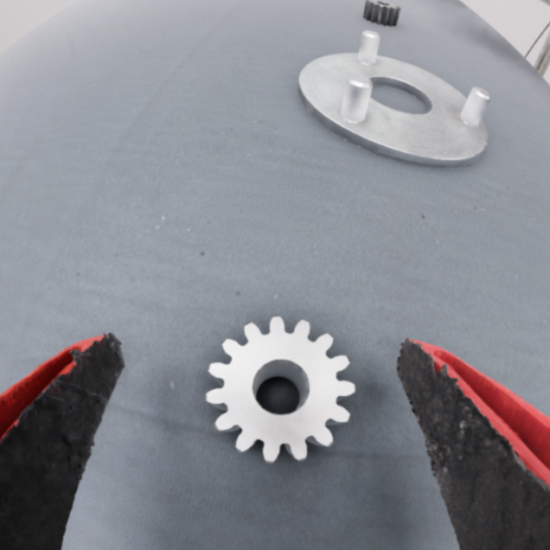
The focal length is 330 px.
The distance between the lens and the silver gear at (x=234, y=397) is 8.3 centimetres.
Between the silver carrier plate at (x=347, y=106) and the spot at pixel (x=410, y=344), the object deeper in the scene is the silver carrier plate at (x=347, y=106).
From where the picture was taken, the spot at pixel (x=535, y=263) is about 13.9 centimetres away.
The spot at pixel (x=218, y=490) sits 9.1 centimetres from the camera.
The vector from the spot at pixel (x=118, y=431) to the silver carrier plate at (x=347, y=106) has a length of 19.0 centimetres.
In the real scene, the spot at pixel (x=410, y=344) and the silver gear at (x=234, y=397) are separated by 4.8 centimetres, point to point.
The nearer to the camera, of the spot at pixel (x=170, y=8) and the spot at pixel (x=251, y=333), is the spot at pixel (x=251, y=333).
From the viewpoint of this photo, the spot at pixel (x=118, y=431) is 9.9 centimetres away.
